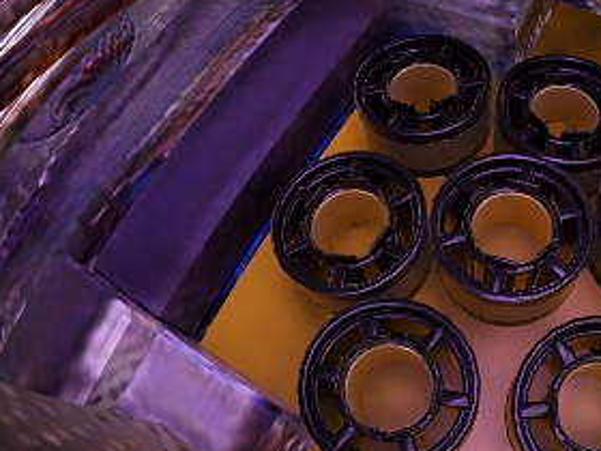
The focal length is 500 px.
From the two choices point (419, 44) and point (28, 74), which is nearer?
point (28, 74)

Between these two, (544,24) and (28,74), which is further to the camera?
(544,24)

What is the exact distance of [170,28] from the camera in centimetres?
14.1

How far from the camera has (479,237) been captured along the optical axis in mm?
86

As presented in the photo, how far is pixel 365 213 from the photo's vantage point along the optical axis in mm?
90

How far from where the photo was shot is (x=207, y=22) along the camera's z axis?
137 millimetres

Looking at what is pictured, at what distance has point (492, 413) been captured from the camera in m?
0.072

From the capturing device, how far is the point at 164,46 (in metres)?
0.138

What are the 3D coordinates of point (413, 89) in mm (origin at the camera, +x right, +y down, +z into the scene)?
(22, -28, 98)

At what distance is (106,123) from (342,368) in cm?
9.8

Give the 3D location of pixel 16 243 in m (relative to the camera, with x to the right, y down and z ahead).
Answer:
(-0.077, 0.004, 0.122)

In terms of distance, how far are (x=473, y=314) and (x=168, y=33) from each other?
0.117 meters

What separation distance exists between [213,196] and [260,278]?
19 mm

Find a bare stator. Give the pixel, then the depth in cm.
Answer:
(396, 80), 9.3 cm

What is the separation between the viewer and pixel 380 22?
101 millimetres

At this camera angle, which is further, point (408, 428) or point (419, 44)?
point (419, 44)

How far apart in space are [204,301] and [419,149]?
47 millimetres

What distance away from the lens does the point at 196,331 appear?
0.093 metres
